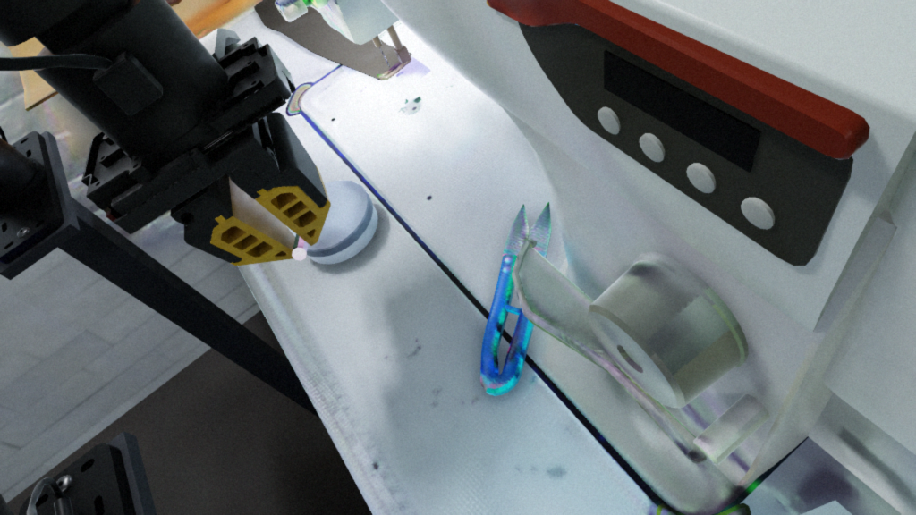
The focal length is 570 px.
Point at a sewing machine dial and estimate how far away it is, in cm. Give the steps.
Position in the image: (669, 363)
Endpoints: (617, 279), (718, 380)
Size in the image = √((718 - 617)² + (380 - 279)²) = 143 px
Physical size ≈ 5.0 cm
Distance = focal length × physical size / size in the image = 570 × 5.0 / 143 = 19.9 cm
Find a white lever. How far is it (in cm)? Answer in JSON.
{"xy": [559, 295], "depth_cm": 27.2}
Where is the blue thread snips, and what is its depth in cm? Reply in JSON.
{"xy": [493, 335], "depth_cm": 35.1}
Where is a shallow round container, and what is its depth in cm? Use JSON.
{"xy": [351, 249], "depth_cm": 42.6}
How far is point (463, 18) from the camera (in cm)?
23.8
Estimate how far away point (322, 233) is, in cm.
42.5
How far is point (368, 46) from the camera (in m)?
0.582
